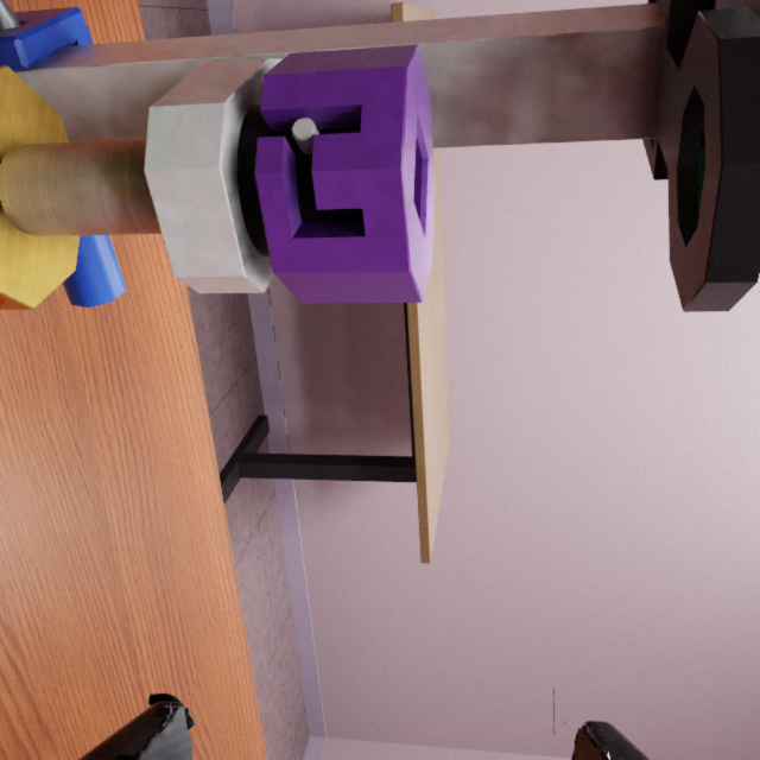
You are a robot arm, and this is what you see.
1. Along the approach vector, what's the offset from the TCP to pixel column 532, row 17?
13.0 centimetres.
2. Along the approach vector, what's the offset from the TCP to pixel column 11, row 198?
7.5 centimetres.
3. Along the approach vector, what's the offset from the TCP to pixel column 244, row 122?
6.8 centimetres.
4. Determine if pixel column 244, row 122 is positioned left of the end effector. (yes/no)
Yes.
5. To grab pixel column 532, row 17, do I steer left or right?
Right.
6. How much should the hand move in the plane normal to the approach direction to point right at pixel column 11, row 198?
Left by 7.3 centimetres, up by 5.6 centimetres.
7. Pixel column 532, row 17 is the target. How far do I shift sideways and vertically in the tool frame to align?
Right by 3.0 centimetres, up by 9.4 centimetres.
